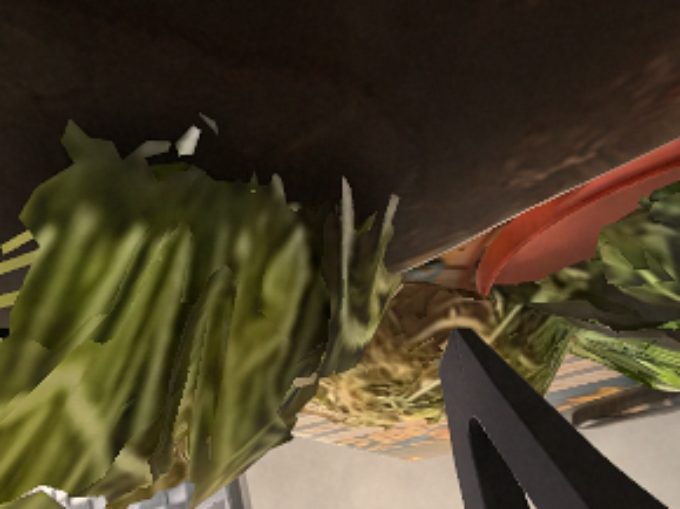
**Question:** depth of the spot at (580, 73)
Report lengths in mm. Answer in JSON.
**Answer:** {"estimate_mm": 86}

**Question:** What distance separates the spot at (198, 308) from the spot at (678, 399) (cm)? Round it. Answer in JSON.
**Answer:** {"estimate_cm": 42}

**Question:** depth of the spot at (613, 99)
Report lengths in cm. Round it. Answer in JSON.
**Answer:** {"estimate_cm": 9}

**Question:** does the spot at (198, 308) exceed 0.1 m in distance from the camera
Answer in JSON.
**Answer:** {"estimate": false}

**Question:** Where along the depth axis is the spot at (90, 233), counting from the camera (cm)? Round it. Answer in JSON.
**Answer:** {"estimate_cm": 6}

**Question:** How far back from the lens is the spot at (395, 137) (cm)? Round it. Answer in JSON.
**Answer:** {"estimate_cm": 9}

